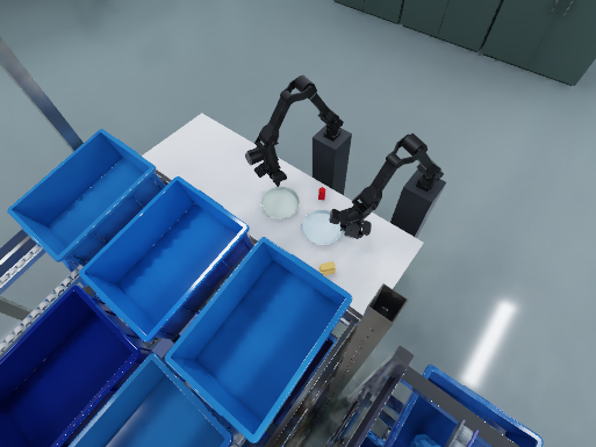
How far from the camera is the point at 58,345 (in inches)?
48.37

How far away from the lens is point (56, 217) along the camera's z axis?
147.0 cm

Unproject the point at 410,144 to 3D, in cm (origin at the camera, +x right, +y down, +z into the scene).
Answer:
(38.3, -26.7, 113.6)

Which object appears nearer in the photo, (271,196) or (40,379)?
(40,379)

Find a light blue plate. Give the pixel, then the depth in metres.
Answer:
[315, 222], 1.523 metres

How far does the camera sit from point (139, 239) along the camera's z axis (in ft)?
4.21

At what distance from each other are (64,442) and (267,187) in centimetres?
117.2

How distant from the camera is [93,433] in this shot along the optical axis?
0.99 m

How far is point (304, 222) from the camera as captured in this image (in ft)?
5.00

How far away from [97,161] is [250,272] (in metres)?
0.89

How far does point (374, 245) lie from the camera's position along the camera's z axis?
1456 millimetres

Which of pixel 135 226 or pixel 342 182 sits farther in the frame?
pixel 342 182

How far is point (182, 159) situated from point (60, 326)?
3.019ft

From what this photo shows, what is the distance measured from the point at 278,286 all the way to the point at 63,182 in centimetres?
100.1

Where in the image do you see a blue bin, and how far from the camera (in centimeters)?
[265,294], 121.2 centimeters

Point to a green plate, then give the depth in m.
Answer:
(282, 209), 1.566 m

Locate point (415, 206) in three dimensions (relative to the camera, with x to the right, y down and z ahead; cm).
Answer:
(53.3, -7.9, 151.7)

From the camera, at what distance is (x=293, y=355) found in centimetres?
111.1

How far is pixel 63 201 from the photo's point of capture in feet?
4.78

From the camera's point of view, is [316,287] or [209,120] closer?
[316,287]
